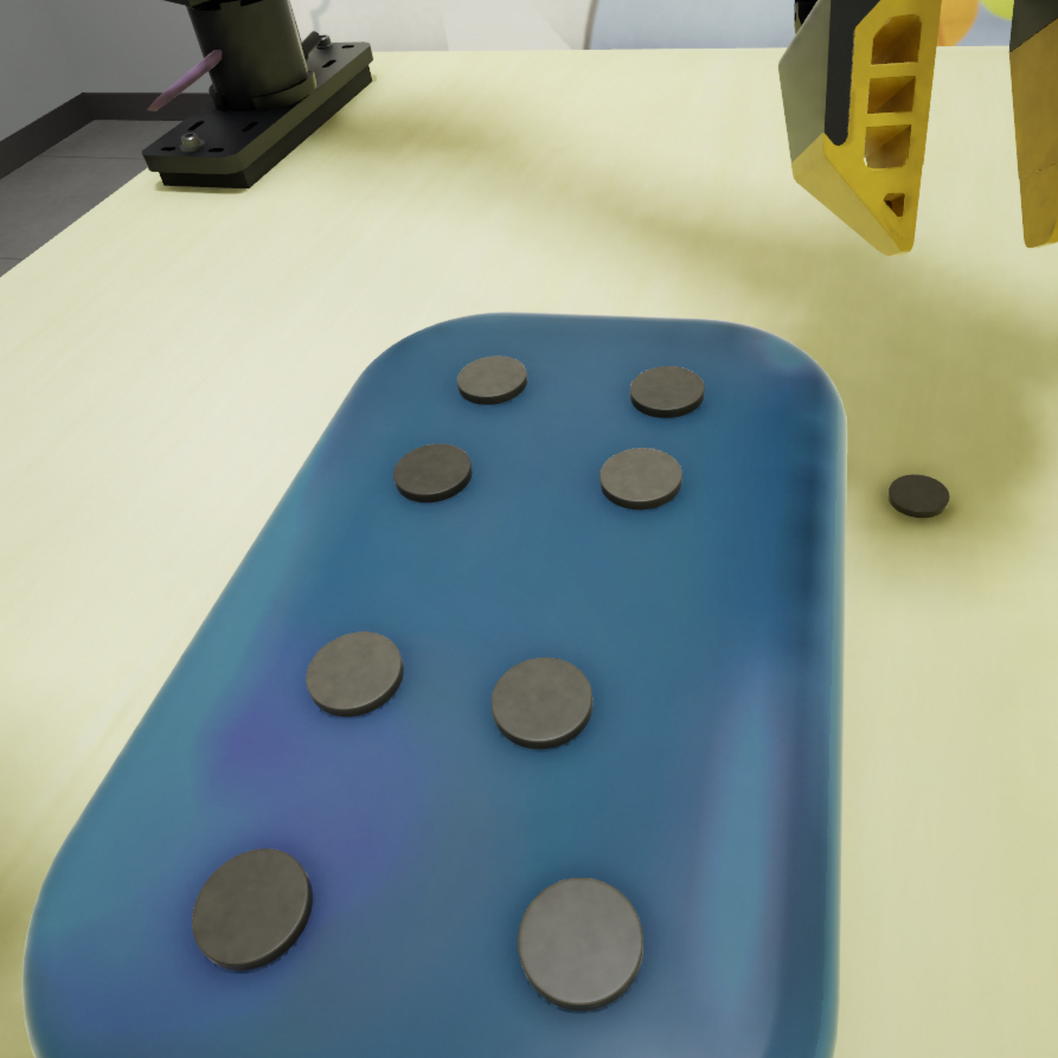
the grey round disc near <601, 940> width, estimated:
0.019 m.
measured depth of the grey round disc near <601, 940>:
0.136 m.
